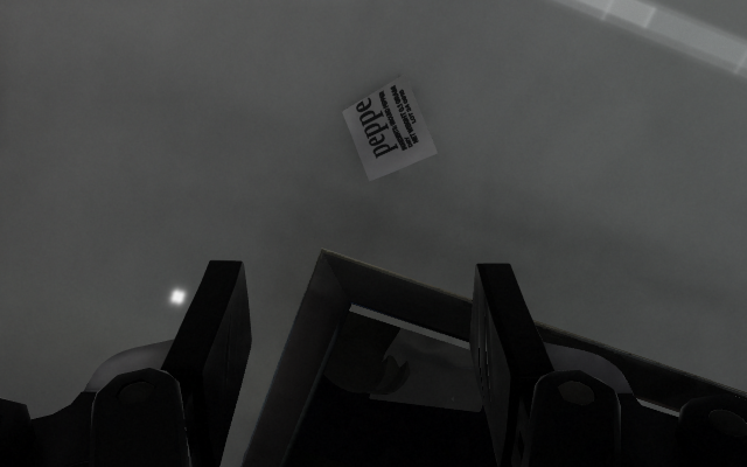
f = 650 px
The small printed square measures 0.025 m across.
In camera coordinates, the small printed square has a depth of 0.217 m.
